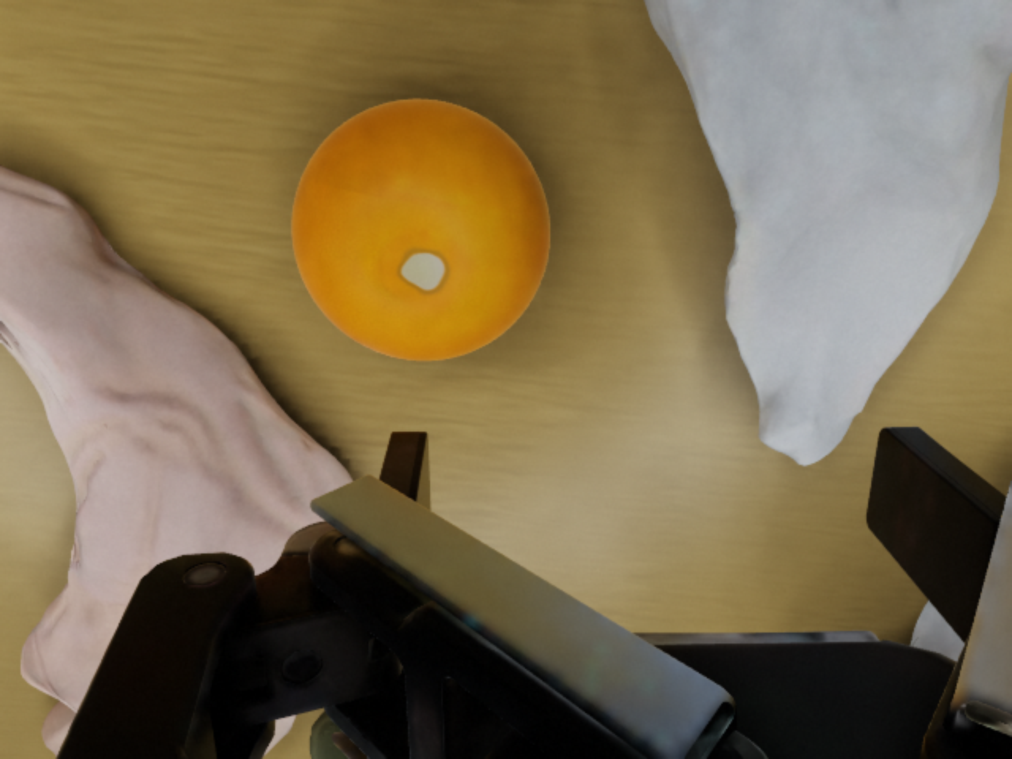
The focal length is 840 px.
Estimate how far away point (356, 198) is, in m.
0.21
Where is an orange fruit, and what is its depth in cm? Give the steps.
Position in the image: (440, 179)
Opposite edges: (420, 100), (420, 360)
Apparent span = 360 - 100 = 260 px
Physical span ≈ 7.0 cm
Depth = focal length × physical span / apparent span = 840 × 7.0 / 260 = 22.6 cm
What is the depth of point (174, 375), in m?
0.27
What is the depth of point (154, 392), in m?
0.27
